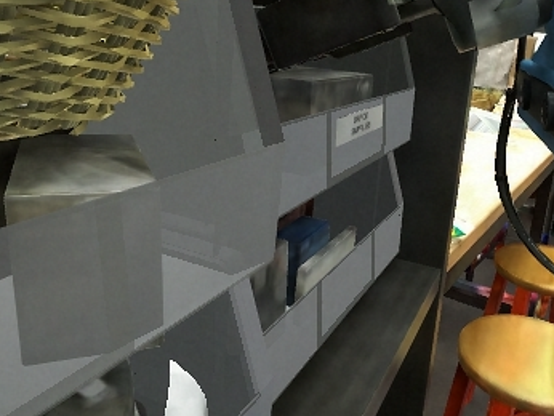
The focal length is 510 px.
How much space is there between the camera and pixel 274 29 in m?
0.214

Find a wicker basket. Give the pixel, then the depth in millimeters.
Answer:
(74, 26), 131 millimeters

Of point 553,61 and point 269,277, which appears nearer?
point 553,61

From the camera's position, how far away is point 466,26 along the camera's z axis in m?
0.220

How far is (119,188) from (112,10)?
56 mm

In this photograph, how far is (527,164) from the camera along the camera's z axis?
143.3cm

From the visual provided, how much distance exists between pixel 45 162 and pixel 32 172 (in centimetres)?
1.2

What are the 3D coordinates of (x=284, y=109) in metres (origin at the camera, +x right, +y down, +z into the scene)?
(0.007, -0.073, 0.373)

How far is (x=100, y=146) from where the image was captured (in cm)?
21.9

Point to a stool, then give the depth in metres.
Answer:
(492,346), 1.118 metres

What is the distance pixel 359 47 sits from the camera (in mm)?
238

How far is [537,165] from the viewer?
4.662 feet

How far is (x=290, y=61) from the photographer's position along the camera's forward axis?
0.217 m

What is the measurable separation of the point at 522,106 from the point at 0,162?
25.4 cm

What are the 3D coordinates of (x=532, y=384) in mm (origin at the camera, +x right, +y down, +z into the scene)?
(523, 361, 996)

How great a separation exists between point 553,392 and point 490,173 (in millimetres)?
580

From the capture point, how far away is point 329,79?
1.253ft
